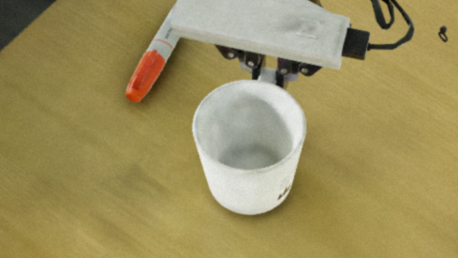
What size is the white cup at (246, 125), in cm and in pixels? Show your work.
Physical size ≈ 11.4 cm
Edges: (228, 83), (279, 203)
Size in pixels = √((279 − 228)² + (203 − 83)²) = 130 px
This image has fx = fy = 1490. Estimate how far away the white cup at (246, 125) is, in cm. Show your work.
Depth = focal length × physical size ÷ size in pixels = 1490 × 11.4 ÷ 130 = 130.7 cm
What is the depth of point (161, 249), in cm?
129.3
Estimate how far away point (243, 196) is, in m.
1.27
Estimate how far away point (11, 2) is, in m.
2.39
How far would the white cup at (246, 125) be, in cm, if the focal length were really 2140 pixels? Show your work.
Depth = focal length × physical size ÷ size in pixels = 2140 × 11.4 ÷ 130 = 187.7 cm
